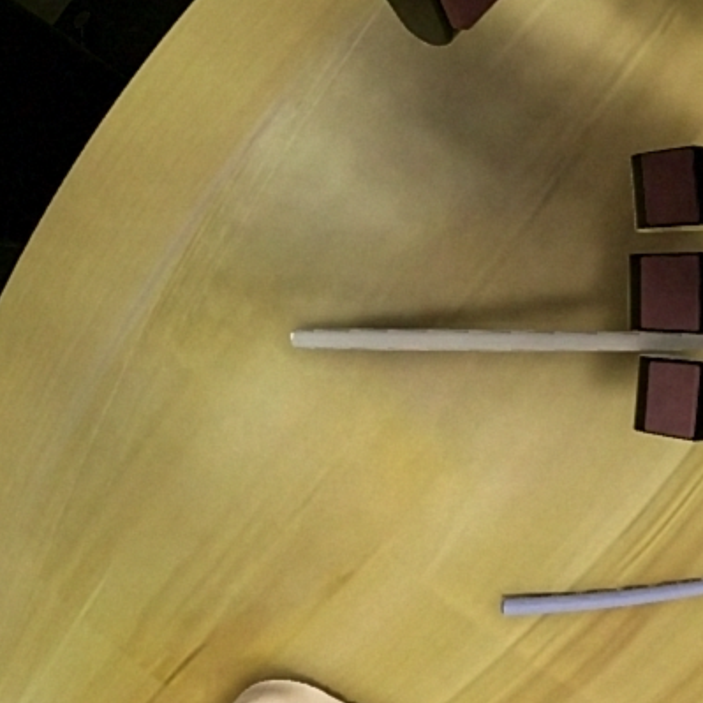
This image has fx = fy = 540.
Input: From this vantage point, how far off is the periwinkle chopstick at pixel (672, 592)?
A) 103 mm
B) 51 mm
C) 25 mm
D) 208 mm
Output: D
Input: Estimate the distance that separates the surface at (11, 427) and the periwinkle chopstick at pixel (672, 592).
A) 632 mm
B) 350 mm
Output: B
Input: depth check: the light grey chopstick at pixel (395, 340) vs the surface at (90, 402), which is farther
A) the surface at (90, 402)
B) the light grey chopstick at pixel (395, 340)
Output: A
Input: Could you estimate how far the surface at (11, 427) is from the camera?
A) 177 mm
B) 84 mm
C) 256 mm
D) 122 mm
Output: C
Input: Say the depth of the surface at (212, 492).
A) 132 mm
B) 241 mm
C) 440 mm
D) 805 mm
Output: B
